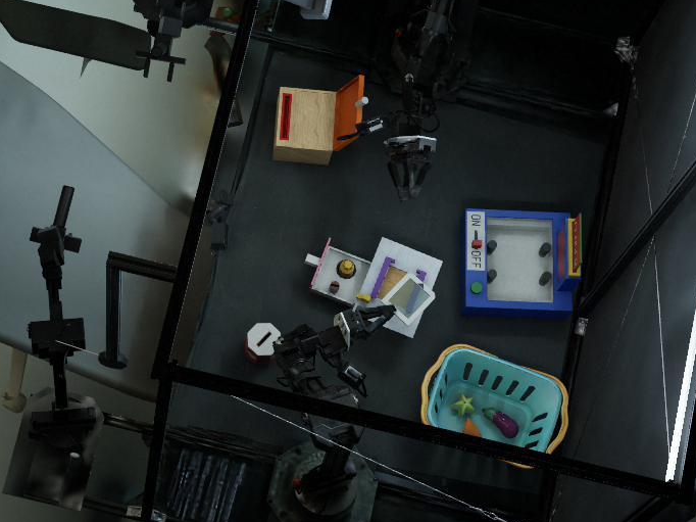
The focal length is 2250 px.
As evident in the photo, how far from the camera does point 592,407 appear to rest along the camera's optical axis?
13.510ft

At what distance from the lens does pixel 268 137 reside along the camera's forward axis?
15.102ft

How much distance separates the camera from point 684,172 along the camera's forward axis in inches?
150.67

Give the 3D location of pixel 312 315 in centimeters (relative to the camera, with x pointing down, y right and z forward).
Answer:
(10.8, -7.0, 451.0)

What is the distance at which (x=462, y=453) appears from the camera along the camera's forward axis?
446.4 centimetres

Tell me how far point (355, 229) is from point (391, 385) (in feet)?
1.081

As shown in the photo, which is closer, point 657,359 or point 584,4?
point 657,359

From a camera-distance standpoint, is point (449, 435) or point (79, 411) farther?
point (79, 411)

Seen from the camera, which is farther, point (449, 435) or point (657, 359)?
point (657, 359)

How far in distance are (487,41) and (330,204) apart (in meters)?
0.495

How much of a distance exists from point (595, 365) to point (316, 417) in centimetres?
61.3

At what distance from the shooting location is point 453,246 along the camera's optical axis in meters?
4.579

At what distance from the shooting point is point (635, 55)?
15.458 ft

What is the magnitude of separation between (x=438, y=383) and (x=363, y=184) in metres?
0.479

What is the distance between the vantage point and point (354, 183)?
180.90 inches

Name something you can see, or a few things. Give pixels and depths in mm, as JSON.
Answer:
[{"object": "pane", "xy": [414, 300], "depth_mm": 4325}]

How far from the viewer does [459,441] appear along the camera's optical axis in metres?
3.145

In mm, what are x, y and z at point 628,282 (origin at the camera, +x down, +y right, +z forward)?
(39, 513, 4137)
